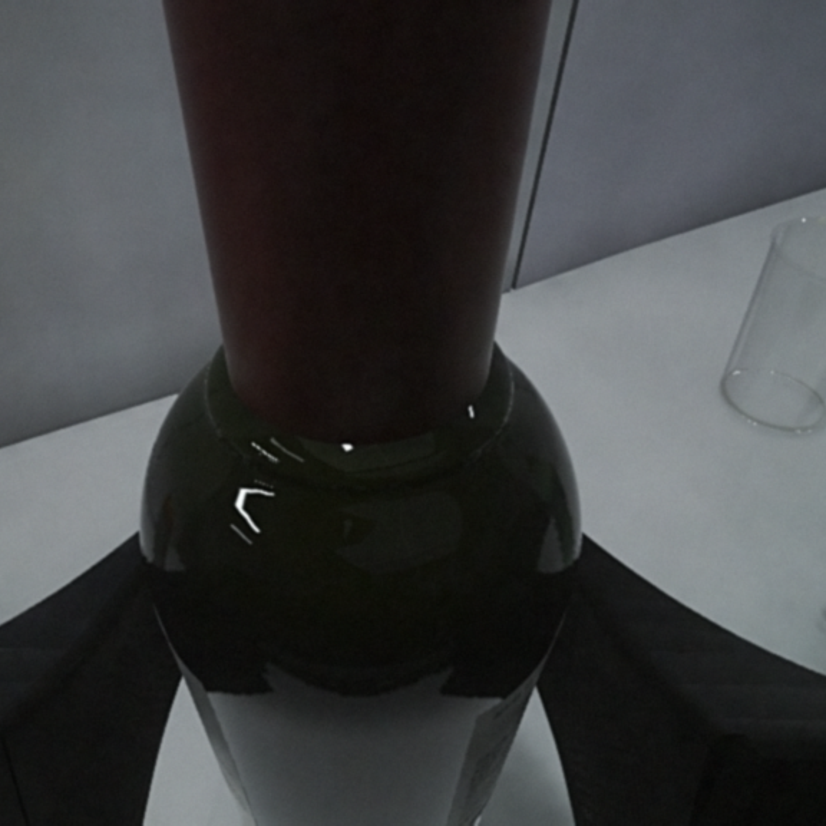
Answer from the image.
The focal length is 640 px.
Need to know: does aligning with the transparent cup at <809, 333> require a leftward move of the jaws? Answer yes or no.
No.
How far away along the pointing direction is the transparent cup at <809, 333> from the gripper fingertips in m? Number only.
0.193
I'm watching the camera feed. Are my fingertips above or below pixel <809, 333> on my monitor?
Below.
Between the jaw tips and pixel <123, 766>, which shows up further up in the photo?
The jaw tips.
